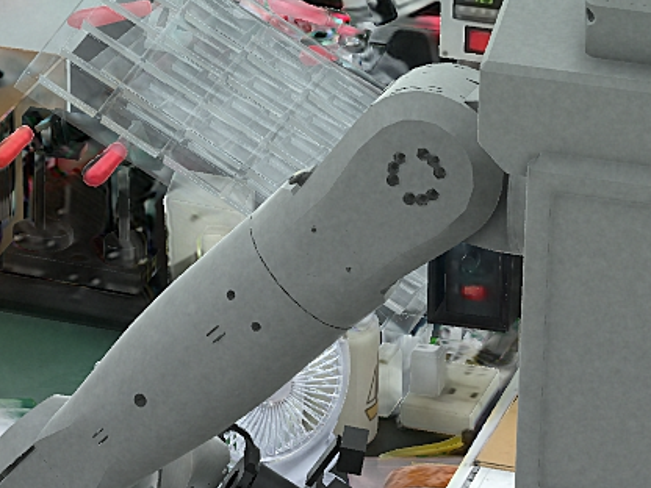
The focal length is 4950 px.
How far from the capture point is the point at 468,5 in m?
4.438

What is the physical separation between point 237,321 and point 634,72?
0.469 m

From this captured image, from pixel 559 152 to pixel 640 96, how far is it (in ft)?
0.240

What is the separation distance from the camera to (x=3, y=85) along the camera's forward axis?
5103 millimetres

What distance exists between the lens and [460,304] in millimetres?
4559

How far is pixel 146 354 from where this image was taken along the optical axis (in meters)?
3.715

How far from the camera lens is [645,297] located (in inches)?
133.06

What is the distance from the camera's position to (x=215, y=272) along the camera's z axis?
12.102 ft

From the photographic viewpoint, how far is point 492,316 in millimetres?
4555

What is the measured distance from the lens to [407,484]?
450.5 cm

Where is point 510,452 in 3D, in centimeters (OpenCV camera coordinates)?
(16.1, 18.2, 430.1)

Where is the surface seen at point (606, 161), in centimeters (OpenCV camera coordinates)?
(19.0, -5.6, 335.3)

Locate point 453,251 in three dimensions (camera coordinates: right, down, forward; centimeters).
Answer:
(11.7, 0.6, 453.9)

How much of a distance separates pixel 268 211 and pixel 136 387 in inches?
6.76

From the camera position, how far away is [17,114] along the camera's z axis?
4.958 meters
